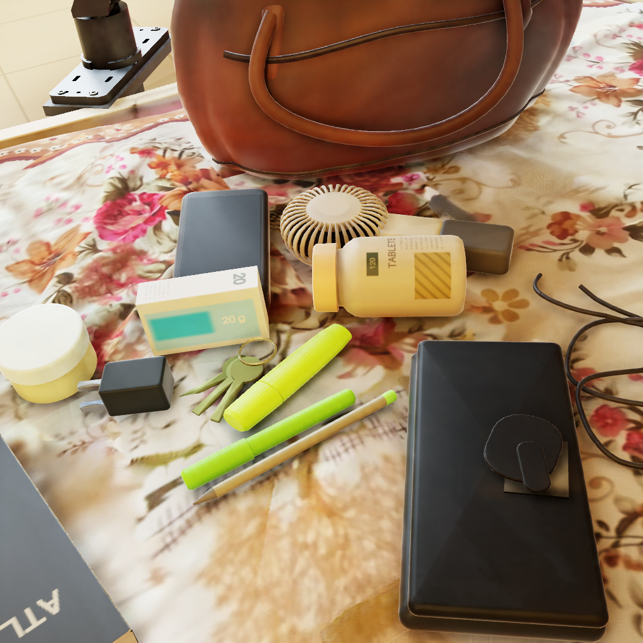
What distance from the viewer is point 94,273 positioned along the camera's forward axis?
0.610 metres

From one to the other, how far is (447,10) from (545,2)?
8.5 cm

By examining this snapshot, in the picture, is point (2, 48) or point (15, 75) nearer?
point (15, 75)

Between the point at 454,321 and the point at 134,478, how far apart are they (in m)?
0.242

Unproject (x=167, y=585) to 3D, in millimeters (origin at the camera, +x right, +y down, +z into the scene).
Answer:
(-83, 142, 425)

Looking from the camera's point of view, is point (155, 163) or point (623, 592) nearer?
point (623, 592)

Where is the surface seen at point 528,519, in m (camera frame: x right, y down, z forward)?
(0.103, 0.098, 0.393)

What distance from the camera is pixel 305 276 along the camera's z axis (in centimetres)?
60.8

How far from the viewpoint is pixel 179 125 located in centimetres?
80.5

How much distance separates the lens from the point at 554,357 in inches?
19.05

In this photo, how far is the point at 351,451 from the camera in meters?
0.469

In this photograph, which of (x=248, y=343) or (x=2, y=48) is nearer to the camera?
(x=248, y=343)

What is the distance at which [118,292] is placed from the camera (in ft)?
1.984

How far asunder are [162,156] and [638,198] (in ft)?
1.380

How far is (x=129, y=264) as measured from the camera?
2.042ft

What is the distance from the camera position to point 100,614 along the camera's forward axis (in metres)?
0.396

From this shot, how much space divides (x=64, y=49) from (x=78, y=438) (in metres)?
1.827
